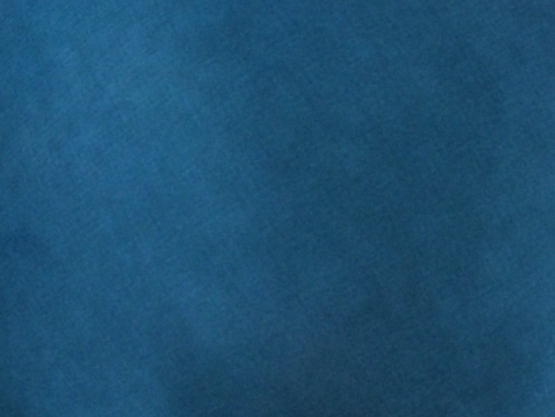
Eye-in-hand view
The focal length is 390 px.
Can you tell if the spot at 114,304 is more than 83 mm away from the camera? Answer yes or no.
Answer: yes
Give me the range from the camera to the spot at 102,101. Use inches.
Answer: ~5.6 in
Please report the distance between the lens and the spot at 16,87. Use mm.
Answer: ~147 mm
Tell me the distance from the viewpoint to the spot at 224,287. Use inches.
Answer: ~5.4 in
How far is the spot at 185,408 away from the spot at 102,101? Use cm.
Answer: ~12.5 cm
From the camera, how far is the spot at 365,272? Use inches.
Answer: ~5.2 in
